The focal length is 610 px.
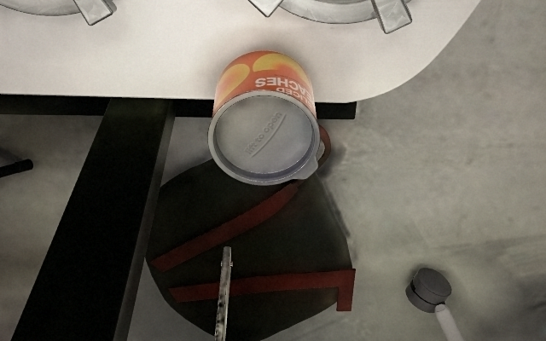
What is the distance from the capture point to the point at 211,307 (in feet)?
3.44

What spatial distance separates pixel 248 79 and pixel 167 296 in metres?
0.76

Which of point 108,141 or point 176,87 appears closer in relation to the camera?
point 176,87

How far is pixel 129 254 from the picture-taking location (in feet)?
1.82

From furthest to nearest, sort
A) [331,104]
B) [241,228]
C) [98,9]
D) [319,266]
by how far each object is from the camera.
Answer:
[319,266]
[241,228]
[331,104]
[98,9]

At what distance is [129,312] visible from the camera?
0.54 meters

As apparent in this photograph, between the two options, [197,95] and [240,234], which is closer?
[197,95]

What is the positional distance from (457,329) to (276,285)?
1.075ft

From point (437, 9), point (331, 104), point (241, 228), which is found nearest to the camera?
point (437, 9)

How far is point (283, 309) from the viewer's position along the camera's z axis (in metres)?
1.05

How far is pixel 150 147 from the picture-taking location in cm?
70.4

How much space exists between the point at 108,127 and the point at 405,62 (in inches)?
17.77

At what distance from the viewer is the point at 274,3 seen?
0.34 m

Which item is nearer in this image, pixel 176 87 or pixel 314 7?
pixel 314 7

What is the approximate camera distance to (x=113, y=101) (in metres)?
0.79

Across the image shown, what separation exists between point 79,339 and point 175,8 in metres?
0.27

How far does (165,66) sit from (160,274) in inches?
26.64

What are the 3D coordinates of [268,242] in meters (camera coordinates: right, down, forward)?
(-0.007, 0.115, 0.964)

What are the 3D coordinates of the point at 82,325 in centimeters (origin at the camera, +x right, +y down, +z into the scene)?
(-15.3, 12.4, 48.5)

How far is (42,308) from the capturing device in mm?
499

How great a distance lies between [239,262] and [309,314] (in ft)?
0.58

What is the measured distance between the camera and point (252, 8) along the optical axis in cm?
36.8

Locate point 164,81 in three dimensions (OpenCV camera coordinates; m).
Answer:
(-0.071, -0.058, 0.394)
